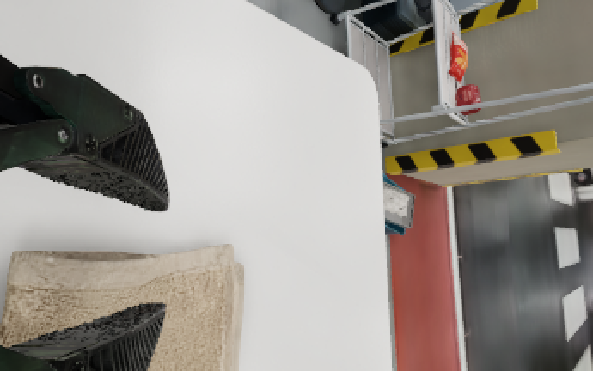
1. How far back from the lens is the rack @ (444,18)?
about 1794 mm
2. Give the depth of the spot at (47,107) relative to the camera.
about 116 mm
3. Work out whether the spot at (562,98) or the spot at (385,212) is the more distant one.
the spot at (385,212)
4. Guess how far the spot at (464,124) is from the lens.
about 1874 mm
